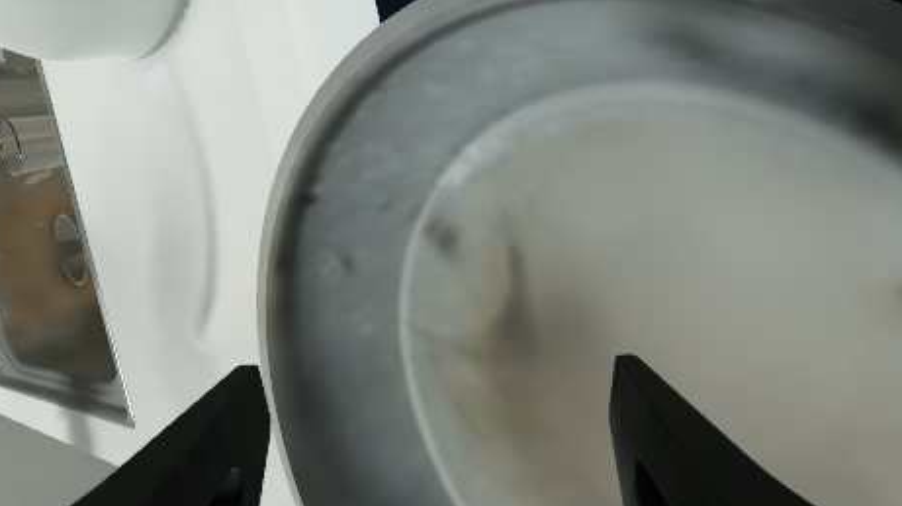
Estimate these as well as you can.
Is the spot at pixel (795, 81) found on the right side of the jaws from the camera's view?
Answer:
Yes
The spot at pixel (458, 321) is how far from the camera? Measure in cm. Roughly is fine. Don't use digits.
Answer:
Twenty-three centimetres
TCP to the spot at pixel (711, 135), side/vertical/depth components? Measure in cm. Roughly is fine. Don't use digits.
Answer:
Right: seven centimetres; up: one centimetre; forward: seven centimetres
